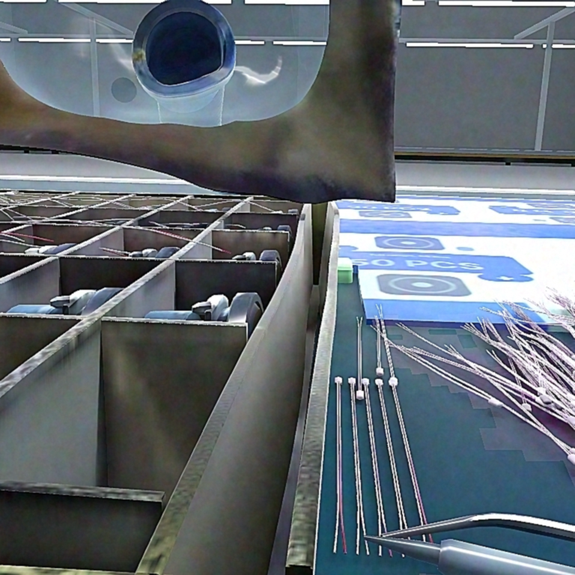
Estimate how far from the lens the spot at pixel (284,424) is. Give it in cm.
19.0 centimetres
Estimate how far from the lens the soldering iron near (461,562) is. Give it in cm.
14.1 centimetres
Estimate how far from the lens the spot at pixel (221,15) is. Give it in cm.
42.6 centimetres
